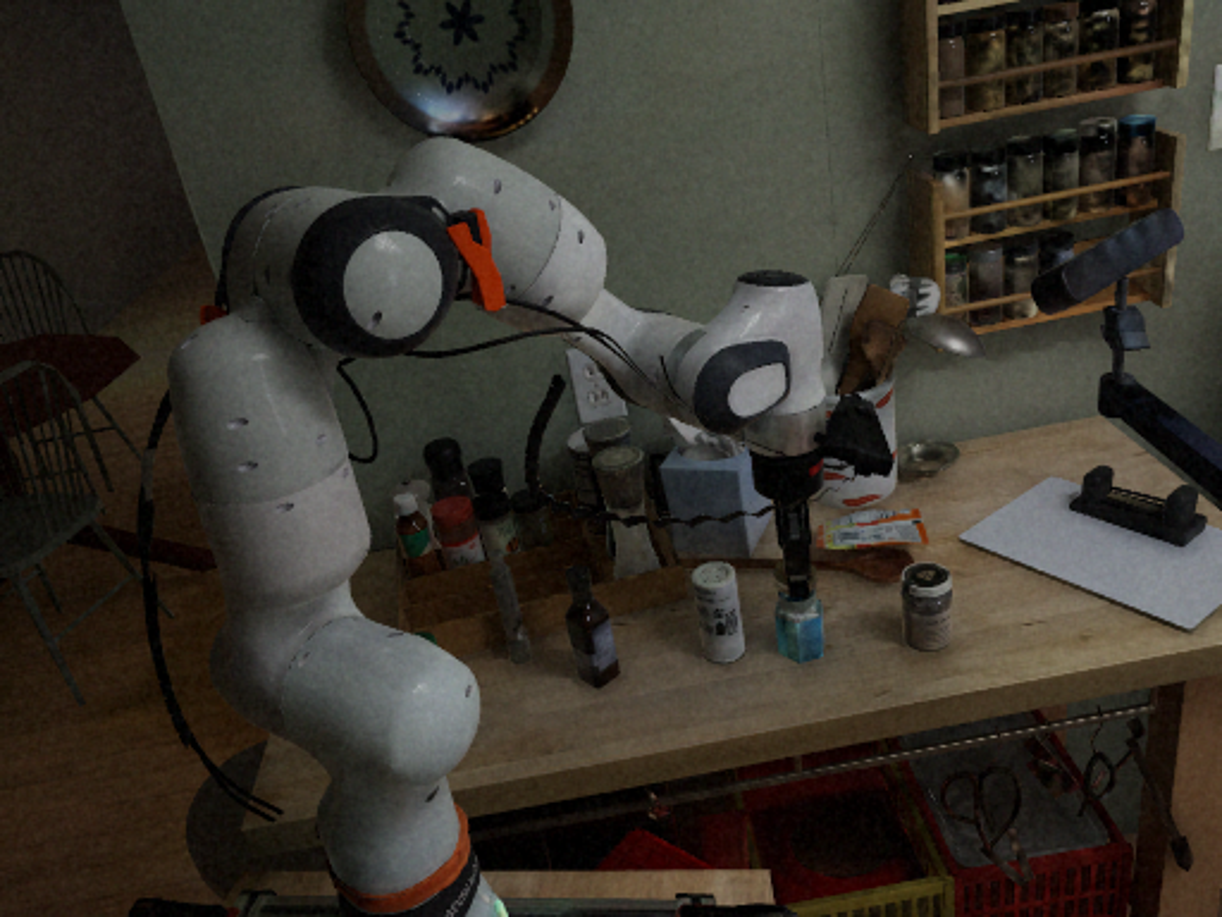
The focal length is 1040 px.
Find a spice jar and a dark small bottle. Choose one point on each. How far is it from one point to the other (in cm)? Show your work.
Spice jar: at (953, 177), depth ~ 132.2 cm
Dark small bottle: at (588, 629), depth ~ 115.7 cm
Difference across the image ~ 71.4 cm
Depth difference = 132.2 - 115.7 = 16.5 cm
Distance = sqrt(difference across the image**2 + depth difference**2) = sqrt(71.4**2 + 16.5**2) = 73.3 cm
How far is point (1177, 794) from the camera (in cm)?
125.5
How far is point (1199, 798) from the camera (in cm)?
126.2
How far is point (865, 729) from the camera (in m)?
1.103
